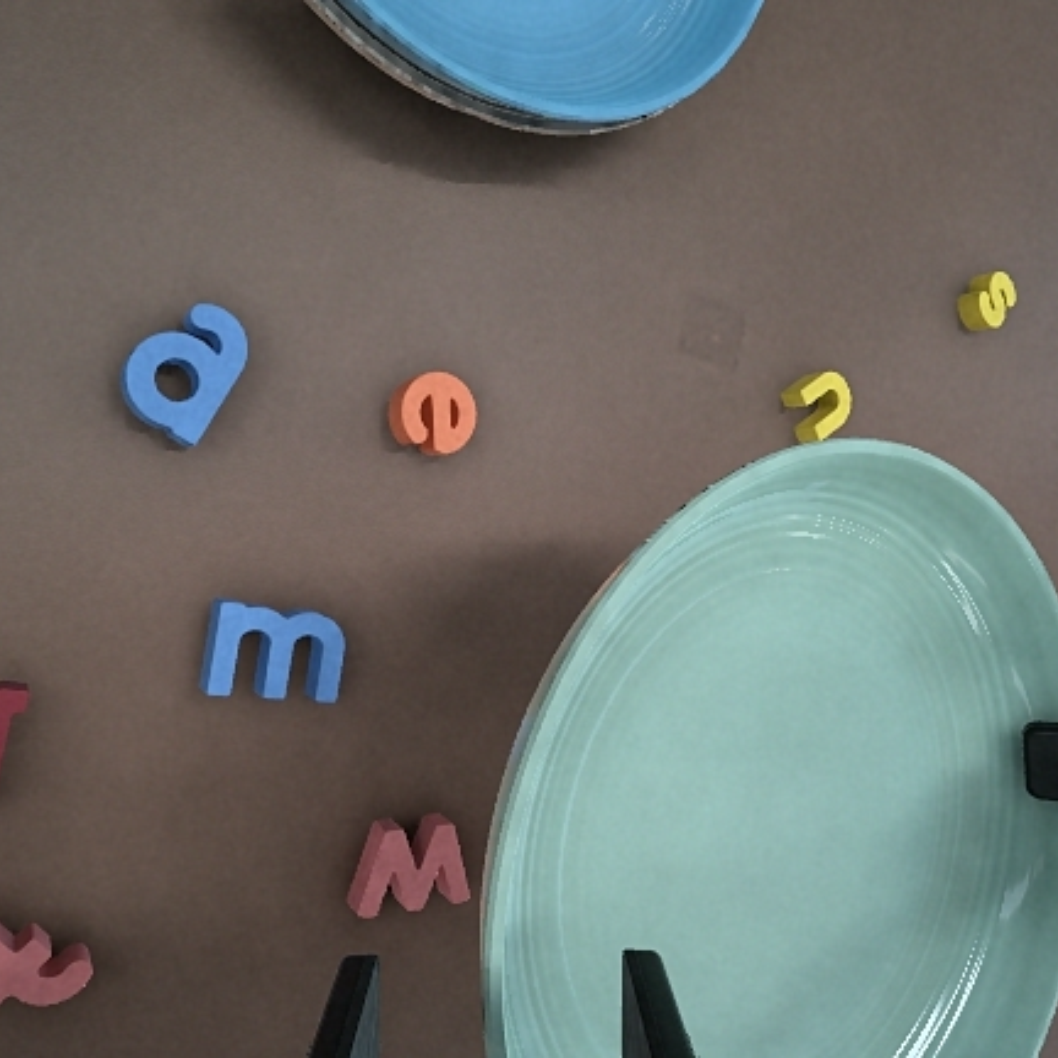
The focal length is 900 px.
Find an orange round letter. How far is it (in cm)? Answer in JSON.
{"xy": [444, 420], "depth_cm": 27.1}
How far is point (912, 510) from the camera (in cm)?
23.6
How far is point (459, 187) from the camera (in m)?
0.284
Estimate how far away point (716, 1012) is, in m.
0.220
